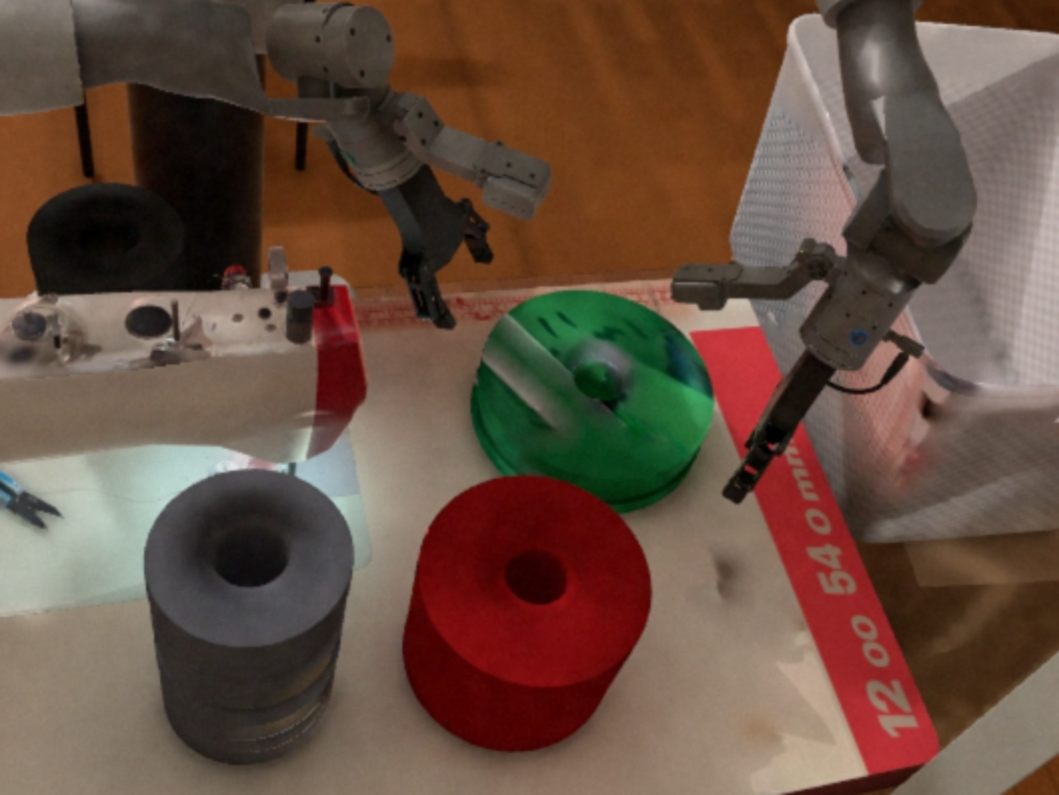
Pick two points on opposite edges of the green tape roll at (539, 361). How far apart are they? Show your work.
Real size ≈ 21.1 cm
Edge pixels: (480, 357), (706, 434)
Size in pixels = √((706 − 480)² + (434 − 357)²) = 239 px
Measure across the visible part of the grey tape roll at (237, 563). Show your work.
Real size ≈ 11.8 cm
Edge pixels: (150, 616), (343, 616)
Size in pixels = 343 − 150 = 193 px
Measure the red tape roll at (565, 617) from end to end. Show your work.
Real size ≈ 20.6 cm
Edge pixels: (444, 728), (589, 492)
Size in pixels = √((589 − 444)² + (728 − 492)²) = 277 px
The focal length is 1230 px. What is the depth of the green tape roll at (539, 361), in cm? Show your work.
Distance = focal length × real size / size in pixels = 1230 × 21.1 / 239 = 108.6 cm
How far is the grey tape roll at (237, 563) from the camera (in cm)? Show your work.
Distance = focal length × real size / size in pixels = 1230 × 11.8 / 193 = 75.2 cm
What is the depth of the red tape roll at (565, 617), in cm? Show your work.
Distance = focal length × real size / size in pixels = 1230 × 20.6 / 277 = 91.5 cm
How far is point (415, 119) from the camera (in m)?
0.917
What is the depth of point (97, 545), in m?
0.969
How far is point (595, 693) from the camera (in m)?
0.891
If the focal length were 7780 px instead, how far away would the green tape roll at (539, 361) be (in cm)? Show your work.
Distance = focal length × real size / size in pixels = 7780 × 21.1 / 239 = 686.9 cm
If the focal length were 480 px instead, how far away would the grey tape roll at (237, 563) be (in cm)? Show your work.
Distance = focal length × real size / size in pixels = 480 × 11.8 / 193 = 29.3 cm
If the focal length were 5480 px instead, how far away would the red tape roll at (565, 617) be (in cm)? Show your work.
Distance = focal length × real size / size in pixels = 5480 × 20.6 / 277 = 407.5 cm
